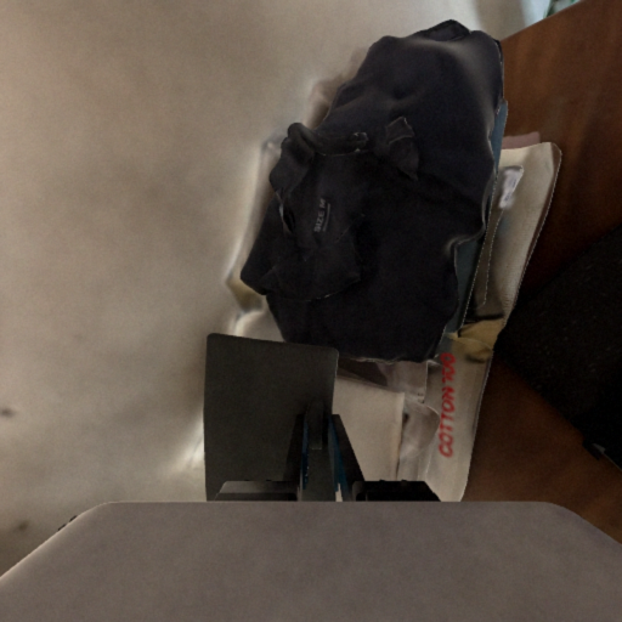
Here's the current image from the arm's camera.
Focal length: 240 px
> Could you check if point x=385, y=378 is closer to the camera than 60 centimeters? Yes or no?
yes
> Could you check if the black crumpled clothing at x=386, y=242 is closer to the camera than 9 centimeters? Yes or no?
no
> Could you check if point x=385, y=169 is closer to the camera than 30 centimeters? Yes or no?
yes
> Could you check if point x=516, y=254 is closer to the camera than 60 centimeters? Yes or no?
yes
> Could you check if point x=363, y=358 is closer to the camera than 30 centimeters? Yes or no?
yes
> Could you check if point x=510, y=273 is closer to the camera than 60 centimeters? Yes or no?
yes
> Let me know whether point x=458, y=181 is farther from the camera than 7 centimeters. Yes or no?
yes
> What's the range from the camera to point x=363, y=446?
25.5 centimeters
